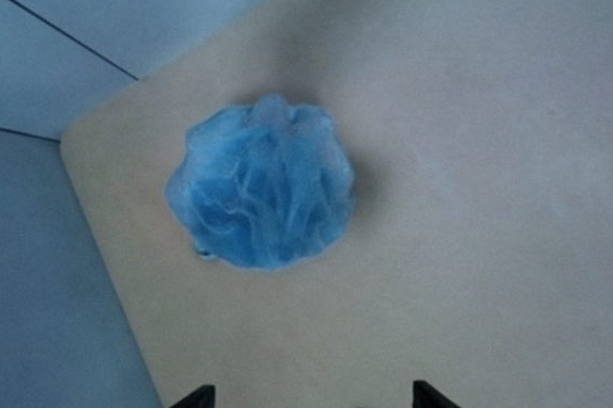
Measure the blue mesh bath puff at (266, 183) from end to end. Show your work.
Physical size ≈ 13.3 cm
Edges: (176, 220), (346, 151)
Size in pixels = √((346 - 176)² + (220 - 151)²) = 183 px
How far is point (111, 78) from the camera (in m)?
0.277
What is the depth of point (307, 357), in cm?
24.6
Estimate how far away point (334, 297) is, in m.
0.246
